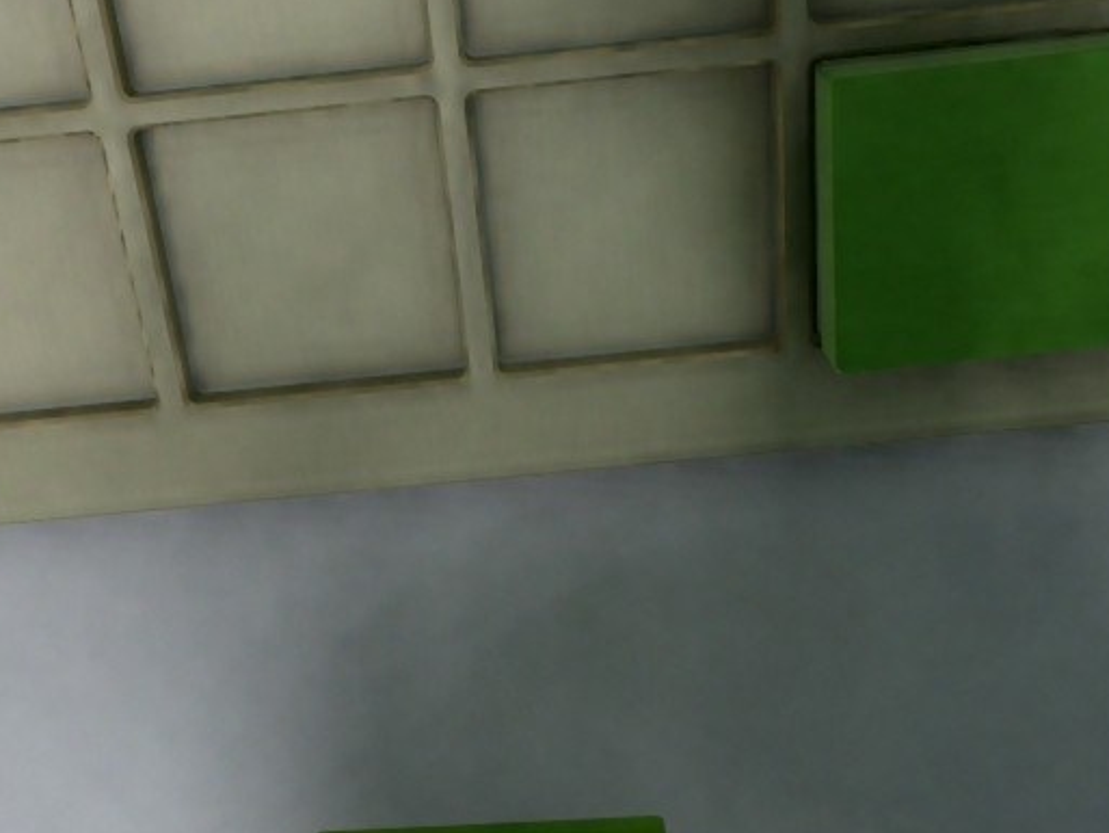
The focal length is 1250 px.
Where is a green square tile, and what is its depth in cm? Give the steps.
Position in the image: (967, 178)
Endpoints: (973, 50), (1005, 356)
Apparent span = √((1005 − 973)² + (356 − 50)²) = 308 px
Real span ≈ 2.6 cm
Depth = focal length × real span ÷ apparent span = 1250 × 2.6 ÷ 308 = 10.6 cm
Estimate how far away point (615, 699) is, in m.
0.136
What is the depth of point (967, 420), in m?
0.116
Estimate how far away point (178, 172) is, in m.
0.110
